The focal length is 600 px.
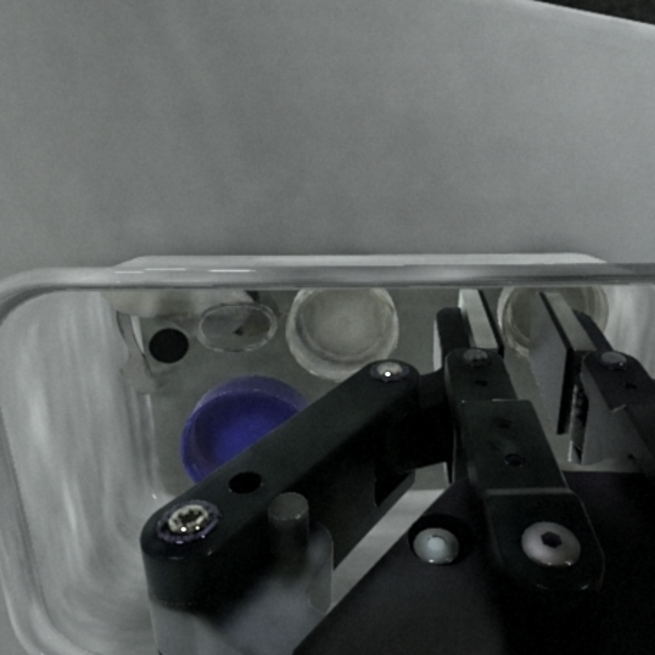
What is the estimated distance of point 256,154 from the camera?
0.166 metres

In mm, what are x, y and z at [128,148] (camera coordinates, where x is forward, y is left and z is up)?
(168, 53, 49)

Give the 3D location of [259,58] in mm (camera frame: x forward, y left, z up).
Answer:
(155, 17, 71)

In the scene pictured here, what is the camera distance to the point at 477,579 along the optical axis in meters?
0.075

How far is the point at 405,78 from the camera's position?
15.5 cm

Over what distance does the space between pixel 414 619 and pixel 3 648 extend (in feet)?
0.750

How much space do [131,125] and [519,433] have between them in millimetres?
131

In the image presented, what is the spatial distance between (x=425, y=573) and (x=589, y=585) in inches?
0.82

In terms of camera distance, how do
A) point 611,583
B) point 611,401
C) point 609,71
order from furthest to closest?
1. point 609,71
2. point 611,401
3. point 611,583

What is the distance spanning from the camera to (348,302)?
0.178 m

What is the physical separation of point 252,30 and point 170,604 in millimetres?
131

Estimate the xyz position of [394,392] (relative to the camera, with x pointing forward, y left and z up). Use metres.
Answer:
(0.111, -0.013, -0.012)

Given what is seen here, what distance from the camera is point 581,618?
6.3 cm

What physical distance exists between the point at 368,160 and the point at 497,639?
12.7 centimetres

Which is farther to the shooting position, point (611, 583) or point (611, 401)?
point (611, 401)

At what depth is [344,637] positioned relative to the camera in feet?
0.228

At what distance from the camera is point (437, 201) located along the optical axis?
16.8 cm

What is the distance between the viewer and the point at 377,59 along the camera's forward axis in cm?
15.3

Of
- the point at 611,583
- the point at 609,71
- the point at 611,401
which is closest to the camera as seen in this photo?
the point at 611,583

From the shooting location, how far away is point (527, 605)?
64 mm

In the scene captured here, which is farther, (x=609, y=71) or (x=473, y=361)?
(x=609, y=71)

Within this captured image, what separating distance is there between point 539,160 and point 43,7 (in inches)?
5.31
